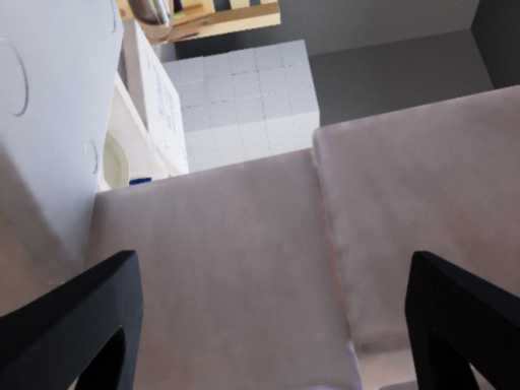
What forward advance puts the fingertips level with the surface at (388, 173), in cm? 19.3 centimetres
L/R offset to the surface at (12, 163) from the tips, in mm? Left: 105 millimetres
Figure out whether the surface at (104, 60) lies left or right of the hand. Left
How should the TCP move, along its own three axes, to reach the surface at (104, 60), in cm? Left: 11.2 centimetres; down: 4.4 centimetres; forward: 30.4 centimetres
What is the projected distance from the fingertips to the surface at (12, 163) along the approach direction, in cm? 12.5 centimetres
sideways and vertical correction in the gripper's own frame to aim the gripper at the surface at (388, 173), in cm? Right: 6.9 centimetres; down: 7.6 centimetres
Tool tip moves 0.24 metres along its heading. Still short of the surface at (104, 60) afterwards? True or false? True
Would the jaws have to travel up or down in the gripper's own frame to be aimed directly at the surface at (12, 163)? Down
